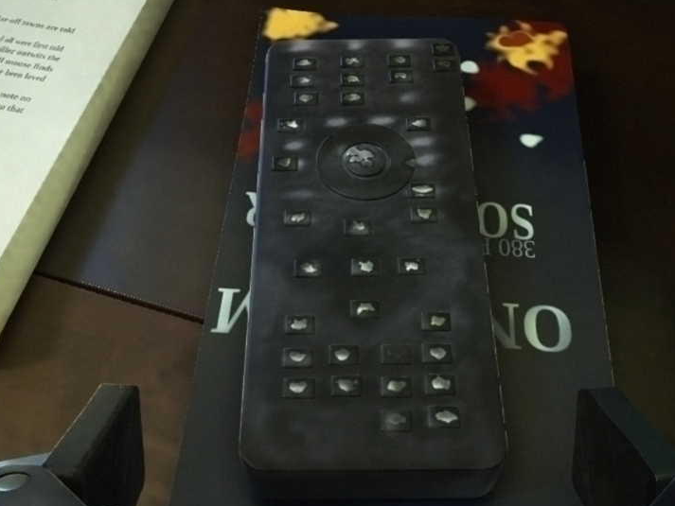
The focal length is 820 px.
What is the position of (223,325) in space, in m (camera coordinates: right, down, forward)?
(-0.031, 0.020, 0.221)

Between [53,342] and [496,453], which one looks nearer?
[496,453]

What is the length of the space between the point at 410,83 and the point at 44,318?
0.136m

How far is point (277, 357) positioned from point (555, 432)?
0.234ft

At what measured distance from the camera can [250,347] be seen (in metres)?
0.190

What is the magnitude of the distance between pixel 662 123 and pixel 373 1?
4.99 inches

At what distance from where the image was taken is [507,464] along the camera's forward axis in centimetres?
19.7

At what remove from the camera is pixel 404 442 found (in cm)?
17.7

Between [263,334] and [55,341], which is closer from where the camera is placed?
[263,334]

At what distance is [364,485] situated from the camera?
0.594 feet

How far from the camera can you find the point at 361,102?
233 millimetres

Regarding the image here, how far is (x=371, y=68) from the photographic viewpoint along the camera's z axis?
0.793 feet

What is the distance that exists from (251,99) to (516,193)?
0.091 metres

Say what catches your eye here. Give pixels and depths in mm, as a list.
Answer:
- remote control [320, 382]: 185 mm

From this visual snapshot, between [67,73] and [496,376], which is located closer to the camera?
[496,376]

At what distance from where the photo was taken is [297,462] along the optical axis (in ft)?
0.573

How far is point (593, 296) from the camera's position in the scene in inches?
8.84

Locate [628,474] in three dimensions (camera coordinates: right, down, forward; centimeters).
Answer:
(4.6, 3.5, 13.1)
